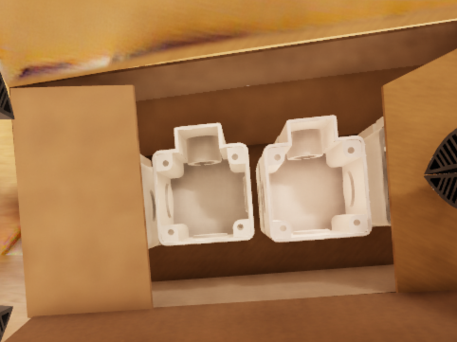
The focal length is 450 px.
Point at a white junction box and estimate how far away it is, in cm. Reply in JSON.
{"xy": [197, 201], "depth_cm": 31.2}
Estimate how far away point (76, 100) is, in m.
0.252
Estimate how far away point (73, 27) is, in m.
0.234
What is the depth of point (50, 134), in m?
0.254
